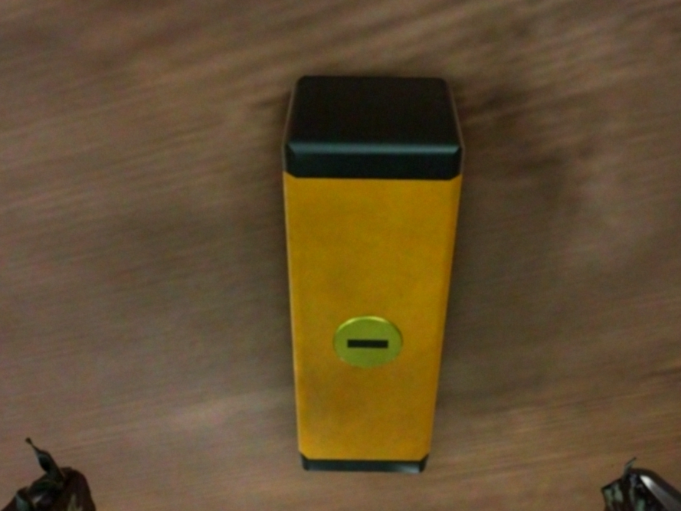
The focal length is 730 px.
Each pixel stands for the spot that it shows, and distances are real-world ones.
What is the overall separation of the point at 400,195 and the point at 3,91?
0.071 meters

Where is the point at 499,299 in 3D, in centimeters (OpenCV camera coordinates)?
(3.3, 0.9, 15.0)

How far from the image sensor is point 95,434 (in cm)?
17.9

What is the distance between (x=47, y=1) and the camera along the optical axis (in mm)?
116

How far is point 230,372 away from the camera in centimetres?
16.5

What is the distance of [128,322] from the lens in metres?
0.156

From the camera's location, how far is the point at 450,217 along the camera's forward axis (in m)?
0.109

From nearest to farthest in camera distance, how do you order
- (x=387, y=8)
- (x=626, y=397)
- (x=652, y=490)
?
1. (x=652, y=490)
2. (x=387, y=8)
3. (x=626, y=397)

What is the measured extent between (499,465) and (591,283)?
0.061m

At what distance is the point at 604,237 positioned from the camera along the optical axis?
0.140 meters

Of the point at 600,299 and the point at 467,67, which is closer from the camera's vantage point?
the point at 467,67

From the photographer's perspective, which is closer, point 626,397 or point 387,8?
point 387,8

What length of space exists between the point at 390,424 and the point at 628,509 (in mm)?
49

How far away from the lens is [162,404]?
172 millimetres

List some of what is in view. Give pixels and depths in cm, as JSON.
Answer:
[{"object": "orange rectangular block", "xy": [358, 221], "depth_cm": 10.9}]

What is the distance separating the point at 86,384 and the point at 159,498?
0.147 feet

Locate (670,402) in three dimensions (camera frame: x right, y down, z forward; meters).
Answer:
(0.077, 0.034, 0.167)

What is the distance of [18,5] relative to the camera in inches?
4.58
